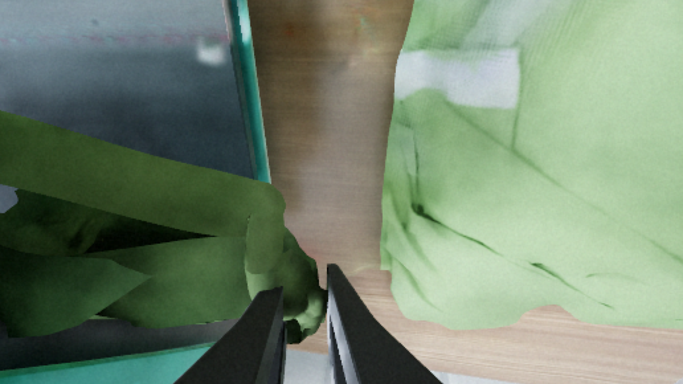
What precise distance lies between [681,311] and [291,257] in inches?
8.98

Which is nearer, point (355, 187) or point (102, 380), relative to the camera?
point (102, 380)

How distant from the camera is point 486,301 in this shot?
26.4cm

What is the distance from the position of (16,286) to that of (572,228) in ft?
0.666

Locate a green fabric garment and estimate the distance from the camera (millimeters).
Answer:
(103, 204), 78 millimeters

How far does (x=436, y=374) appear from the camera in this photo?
1.532 feet

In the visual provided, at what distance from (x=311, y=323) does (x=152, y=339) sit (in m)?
0.057

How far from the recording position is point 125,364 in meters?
0.089

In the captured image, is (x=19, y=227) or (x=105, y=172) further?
(x=19, y=227)

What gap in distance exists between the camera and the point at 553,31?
131 mm

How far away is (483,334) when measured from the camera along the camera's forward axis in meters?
0.368

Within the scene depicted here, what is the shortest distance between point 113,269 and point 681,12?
18.2cm

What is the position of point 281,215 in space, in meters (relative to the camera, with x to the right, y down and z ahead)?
(-0.018, 0.007, 0.093)

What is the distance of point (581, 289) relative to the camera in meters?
0.215

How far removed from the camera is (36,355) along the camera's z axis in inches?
2.69

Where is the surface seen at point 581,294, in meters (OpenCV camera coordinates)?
(0.152, 0.065, 0.225)

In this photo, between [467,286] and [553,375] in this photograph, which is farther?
[553,375]

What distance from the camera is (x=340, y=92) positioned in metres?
0.214
